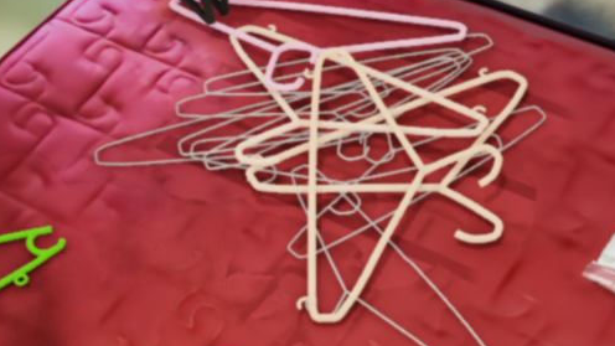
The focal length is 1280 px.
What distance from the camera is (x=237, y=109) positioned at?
1618 millimetres

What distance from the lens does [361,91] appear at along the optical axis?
1.606 metres

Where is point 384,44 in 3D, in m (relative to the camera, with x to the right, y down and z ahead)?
(0.100, -0.167, 1.651)

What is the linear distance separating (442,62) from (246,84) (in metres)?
0.253

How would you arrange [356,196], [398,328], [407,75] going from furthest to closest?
[407,75], [356,196], [398,328]

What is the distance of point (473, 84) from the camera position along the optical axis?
1.604 m

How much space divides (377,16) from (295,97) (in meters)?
0.176

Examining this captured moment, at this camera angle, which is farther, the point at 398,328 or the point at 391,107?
the point at 391,107

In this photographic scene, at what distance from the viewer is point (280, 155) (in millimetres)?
1524

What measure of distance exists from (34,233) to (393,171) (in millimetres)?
428

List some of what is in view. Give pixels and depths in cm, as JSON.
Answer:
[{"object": "pink plastic hanger", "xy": [407, 44], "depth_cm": 165.4}, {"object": "peach hanger", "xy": [453, 158], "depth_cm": 149.6}]

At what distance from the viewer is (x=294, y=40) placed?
1676mm

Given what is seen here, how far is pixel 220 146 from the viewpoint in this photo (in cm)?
157.1

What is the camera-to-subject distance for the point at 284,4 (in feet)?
5.701

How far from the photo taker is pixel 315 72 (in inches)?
62.11

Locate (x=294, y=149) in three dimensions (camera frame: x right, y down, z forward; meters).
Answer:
(-0.016, -0.028, 1.530)

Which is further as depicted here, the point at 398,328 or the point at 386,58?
the point at 386,58

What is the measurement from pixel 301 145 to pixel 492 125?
236mm
